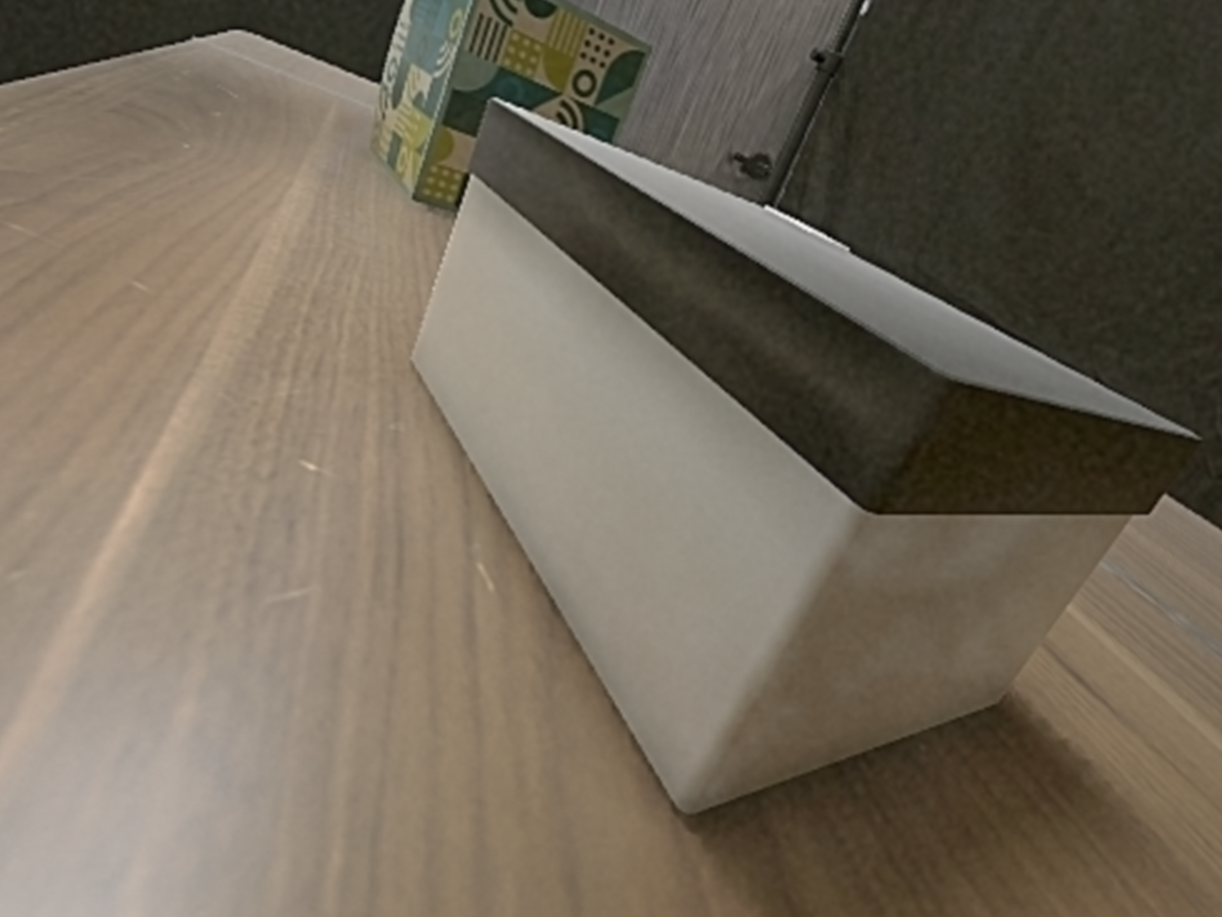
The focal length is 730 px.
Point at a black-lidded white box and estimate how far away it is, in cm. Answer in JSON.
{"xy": [713, 605], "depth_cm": 11.6}
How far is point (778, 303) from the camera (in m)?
0.111
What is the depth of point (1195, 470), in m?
0.559
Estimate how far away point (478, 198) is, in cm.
20.1
